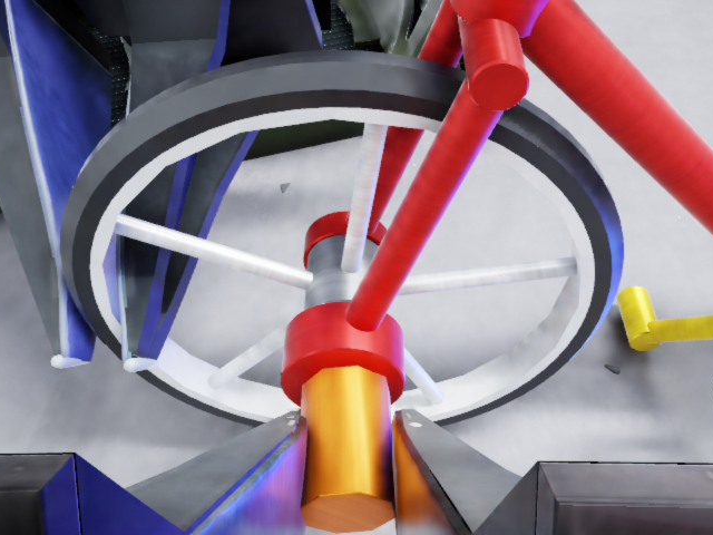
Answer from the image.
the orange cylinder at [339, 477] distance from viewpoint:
0.11 meters
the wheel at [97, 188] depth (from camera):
0.11 meters
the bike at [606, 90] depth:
0.10 meters
